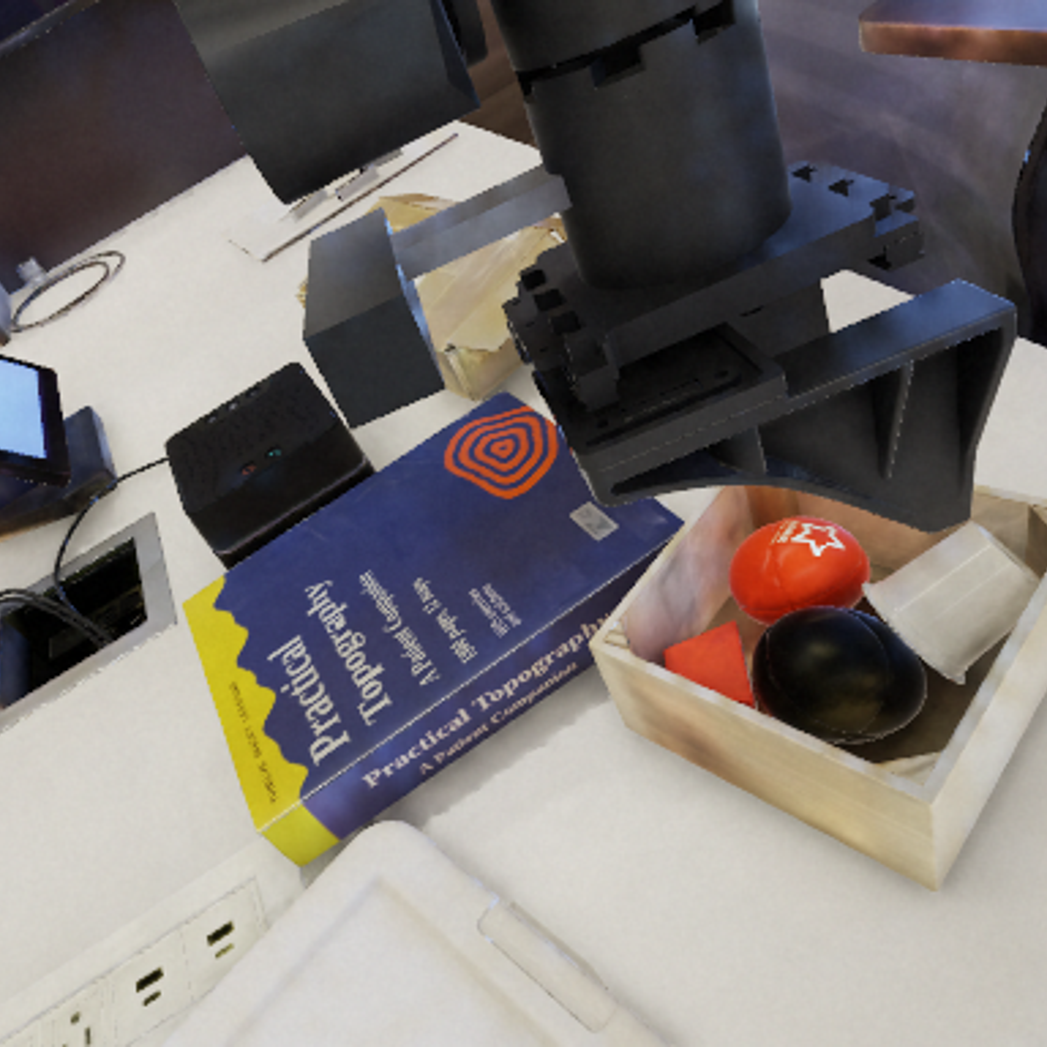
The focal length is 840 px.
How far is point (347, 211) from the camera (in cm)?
103.5
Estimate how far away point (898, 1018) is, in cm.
27.1
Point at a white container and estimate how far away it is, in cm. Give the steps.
Position in the image: (947, 620)
Opposite edges: (905, 641), (1003, 544)
Size in the image = sqrt((1003 - 905)^2 + (641 - 544)^2) = 138 px
Physical size ≈ 5.2 cm
Depth = focal length * physical size / size in the image = 840 * 5.2 / 138 = 31.7 cm
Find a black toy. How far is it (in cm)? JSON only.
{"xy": [865, 688], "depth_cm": 30.2}
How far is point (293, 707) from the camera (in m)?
0.415
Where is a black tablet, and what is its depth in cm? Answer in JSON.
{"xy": [64, 462], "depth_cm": 70.5}
